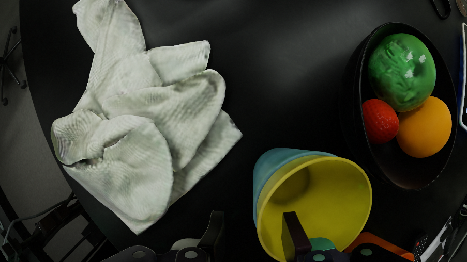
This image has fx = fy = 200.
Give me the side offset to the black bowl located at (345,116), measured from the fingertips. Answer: 80 mm to the right
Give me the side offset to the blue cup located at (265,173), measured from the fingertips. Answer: 8 mm to the right
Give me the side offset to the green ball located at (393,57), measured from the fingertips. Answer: 126 mm to the right
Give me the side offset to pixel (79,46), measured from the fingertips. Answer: 216 mm to the left
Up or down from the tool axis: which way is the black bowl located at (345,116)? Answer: up
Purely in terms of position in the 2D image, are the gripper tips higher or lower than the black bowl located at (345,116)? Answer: lower
